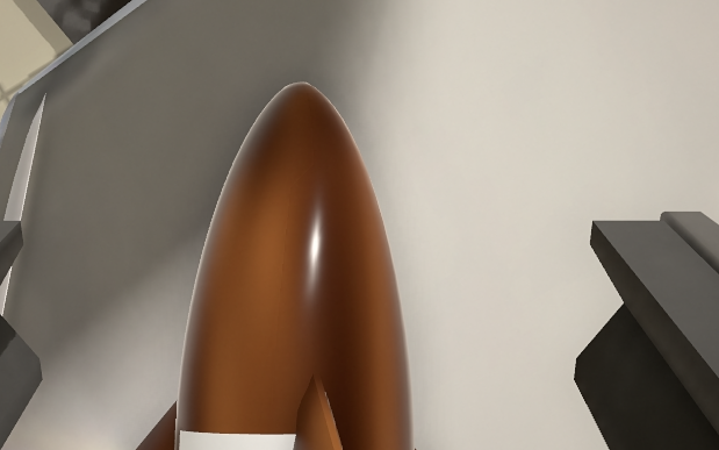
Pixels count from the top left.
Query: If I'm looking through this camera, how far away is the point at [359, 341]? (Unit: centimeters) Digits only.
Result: 12.4
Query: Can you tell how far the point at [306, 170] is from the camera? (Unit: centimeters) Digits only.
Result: 13.0
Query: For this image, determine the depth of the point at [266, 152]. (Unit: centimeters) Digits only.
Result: 13.4
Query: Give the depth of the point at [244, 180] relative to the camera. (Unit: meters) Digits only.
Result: 0.134
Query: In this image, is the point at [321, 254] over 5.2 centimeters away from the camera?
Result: yes
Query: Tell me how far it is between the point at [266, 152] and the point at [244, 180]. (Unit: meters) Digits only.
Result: 0.006
